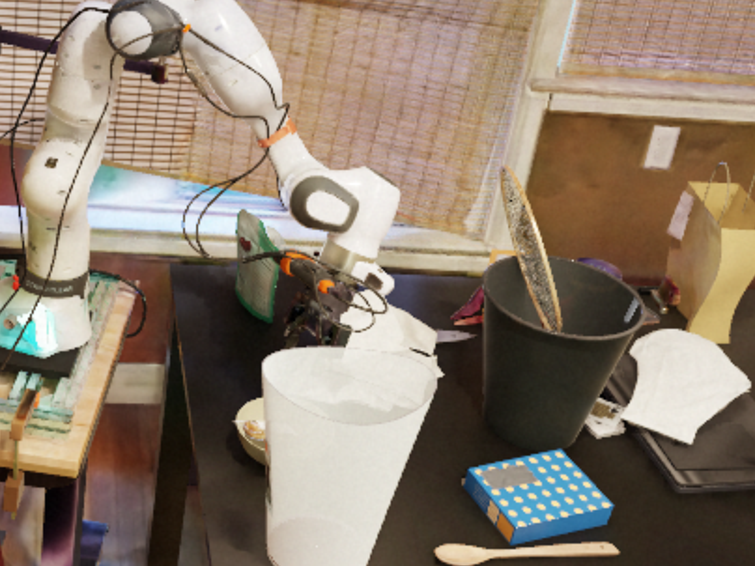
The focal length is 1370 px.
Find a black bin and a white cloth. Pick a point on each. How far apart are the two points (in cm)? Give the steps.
Black bin: pixel (527, 393), depth ≈ 232.2 cm
White cloth: pixel (683, 380), depth ≈ 252.0 cm
Gap in the image plane ≈ 32.8 cm
Depth gap = 252.0 - 232.2 = 19.8 cm
Distance = √(gap in the image plane² + depth gap²) = √(32.8² + 19.8²) = 38.3 cm
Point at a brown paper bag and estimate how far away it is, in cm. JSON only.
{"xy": [701, 262], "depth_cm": 276.1}
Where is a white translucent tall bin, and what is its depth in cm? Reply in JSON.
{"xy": [341, 430], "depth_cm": 187.1}
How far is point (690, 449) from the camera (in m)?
2.402
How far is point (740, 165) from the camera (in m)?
3.536
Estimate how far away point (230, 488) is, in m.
2.209
